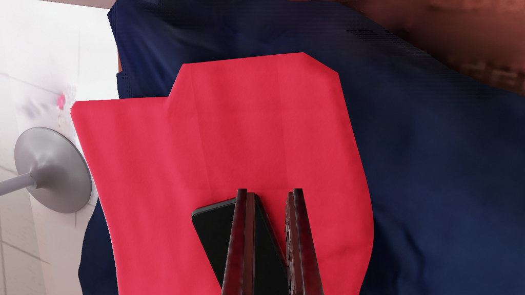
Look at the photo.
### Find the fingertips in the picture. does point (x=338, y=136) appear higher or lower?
Higher.

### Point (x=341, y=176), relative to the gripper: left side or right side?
Right.

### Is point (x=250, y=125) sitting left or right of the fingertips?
Left.

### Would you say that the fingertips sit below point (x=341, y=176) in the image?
Yes.

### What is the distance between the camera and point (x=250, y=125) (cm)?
About 28.3 cm.

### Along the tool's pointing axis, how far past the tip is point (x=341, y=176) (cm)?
About 10.9 cm.

